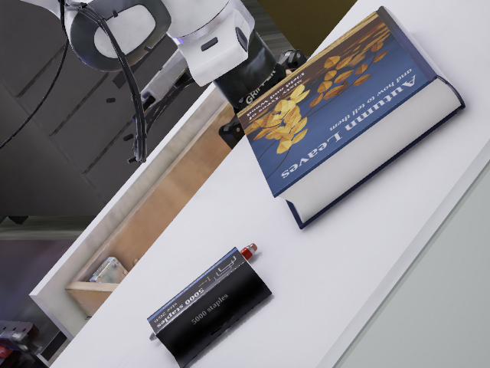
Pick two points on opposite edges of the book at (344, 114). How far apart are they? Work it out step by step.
Real size ≈ 19.5 cm
Opposite edges: (264, 175), (427, 53)
Size in the image = √((427 - 264)² + (175 - 53)²) = 204 px
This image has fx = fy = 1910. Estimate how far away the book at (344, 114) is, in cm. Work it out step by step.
Depth = focal length · real size / size in the image = 1910 · 19.5 / 204 = 182.6 cm
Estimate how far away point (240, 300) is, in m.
1.772
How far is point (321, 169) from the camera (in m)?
1.795
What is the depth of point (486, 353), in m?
1.451
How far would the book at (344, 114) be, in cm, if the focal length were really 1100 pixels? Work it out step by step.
Depth = focal length · real size / size in the image = 1100 · 19.5 / 204 = 105.1 cm
